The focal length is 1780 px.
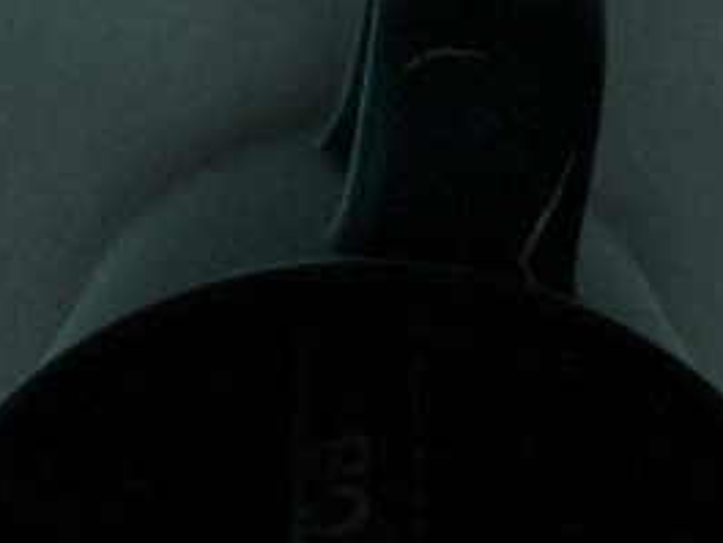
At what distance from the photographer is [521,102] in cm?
18.3

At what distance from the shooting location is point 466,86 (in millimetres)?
183

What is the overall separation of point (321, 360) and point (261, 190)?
0.024 m

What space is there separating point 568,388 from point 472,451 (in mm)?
17

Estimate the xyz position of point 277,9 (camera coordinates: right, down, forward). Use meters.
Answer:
(-0.012, -0.038, 0.261)

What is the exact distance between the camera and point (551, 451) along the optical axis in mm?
270

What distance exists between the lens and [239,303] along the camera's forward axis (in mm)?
175

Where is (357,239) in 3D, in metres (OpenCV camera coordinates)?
(0.000, -0.003, 0.188)

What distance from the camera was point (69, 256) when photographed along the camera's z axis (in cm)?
27.3

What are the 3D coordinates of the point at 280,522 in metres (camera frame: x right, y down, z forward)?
(-0.012, 0.038, 0.273)

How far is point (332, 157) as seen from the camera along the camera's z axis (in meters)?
0.241

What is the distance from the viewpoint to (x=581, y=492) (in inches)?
10.70

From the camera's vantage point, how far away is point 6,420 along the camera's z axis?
0.179 m

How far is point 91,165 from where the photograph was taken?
26.8cm
